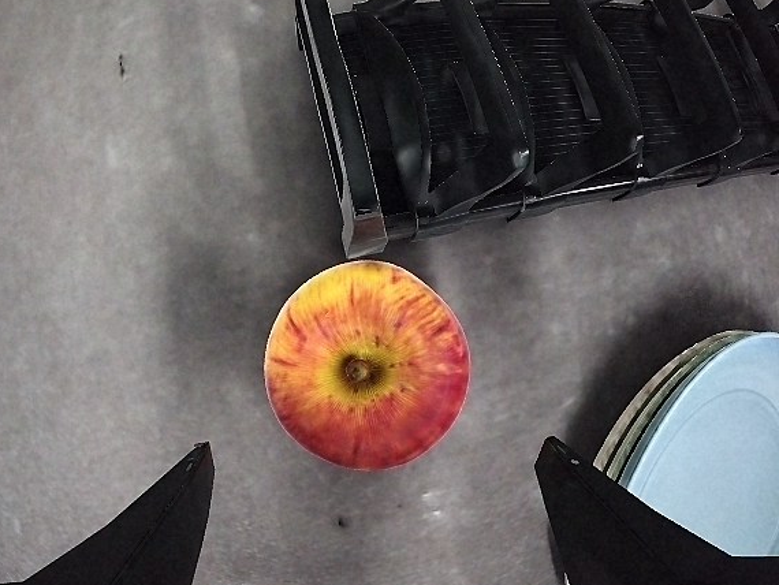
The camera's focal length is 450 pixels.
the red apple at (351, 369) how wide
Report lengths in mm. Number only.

62

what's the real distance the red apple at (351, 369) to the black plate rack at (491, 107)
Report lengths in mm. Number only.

91

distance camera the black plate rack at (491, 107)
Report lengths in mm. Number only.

127

